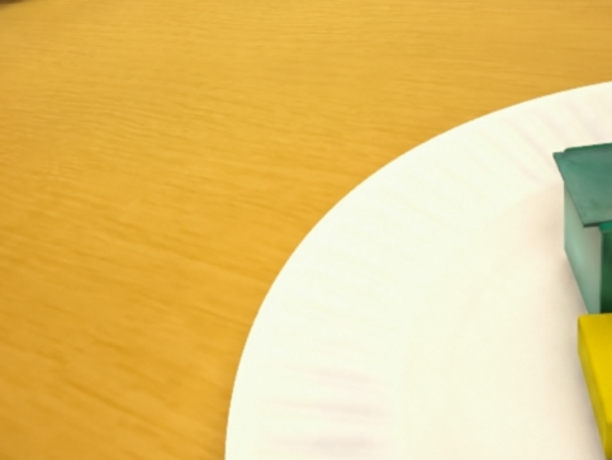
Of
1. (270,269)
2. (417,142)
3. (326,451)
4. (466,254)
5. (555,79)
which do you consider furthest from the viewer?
(555,79)

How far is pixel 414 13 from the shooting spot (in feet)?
1.152

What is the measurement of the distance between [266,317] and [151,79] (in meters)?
0.208

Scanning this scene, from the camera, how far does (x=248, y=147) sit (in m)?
0.269

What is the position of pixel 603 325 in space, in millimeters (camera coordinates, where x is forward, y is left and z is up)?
(151, -57, -18)

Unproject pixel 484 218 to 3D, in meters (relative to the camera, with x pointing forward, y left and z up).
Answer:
(0.193, -0.044, 0.003)

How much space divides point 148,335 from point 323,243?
50mm

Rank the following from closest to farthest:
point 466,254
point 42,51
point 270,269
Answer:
point 466,254
point 270,269
point 42,51

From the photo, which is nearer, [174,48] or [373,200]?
[373,200]

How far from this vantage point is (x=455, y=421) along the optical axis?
0.495 feet

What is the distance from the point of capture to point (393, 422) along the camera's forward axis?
144 millimetres

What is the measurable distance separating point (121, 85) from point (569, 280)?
0.756ft

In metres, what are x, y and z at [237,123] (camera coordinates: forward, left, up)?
(0.287, 0.026, 0.040)

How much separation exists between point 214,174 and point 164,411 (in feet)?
0.344

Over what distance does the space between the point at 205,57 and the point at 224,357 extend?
0.676ft

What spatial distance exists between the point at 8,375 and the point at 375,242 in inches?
3.79

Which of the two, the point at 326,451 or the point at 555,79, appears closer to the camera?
the point at 326,451

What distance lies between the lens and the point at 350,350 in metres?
0.158

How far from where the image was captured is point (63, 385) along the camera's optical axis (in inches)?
7.17

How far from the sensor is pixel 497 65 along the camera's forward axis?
288 millimetres

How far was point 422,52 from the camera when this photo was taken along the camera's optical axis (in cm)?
31.1

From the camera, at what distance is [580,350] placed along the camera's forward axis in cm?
15.4

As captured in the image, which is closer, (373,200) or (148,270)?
(373,200)
